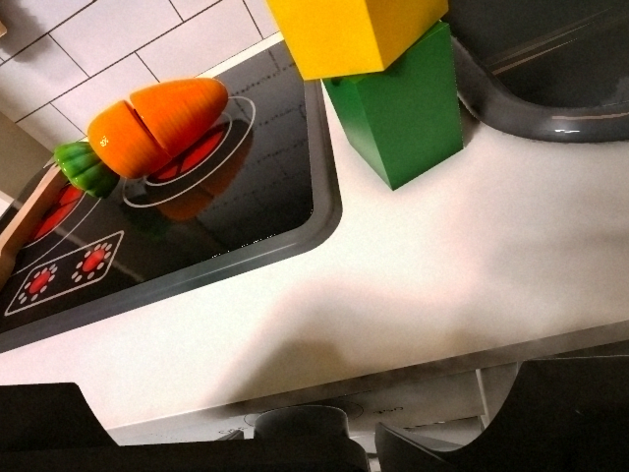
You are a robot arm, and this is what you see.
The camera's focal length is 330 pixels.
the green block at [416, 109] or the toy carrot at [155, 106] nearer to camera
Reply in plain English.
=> The green block.
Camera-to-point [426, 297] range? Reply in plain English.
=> Roughly 8.0 cm.
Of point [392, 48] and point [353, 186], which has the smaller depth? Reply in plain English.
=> Point [392, 48] is in front.
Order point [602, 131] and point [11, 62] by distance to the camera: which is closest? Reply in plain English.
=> I'd say point [602, 131].
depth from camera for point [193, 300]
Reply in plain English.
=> Roughly 11.5 cm.
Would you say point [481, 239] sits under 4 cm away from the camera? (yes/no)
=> No.
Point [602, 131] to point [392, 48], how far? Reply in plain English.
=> The distance is about 5.8 cm.
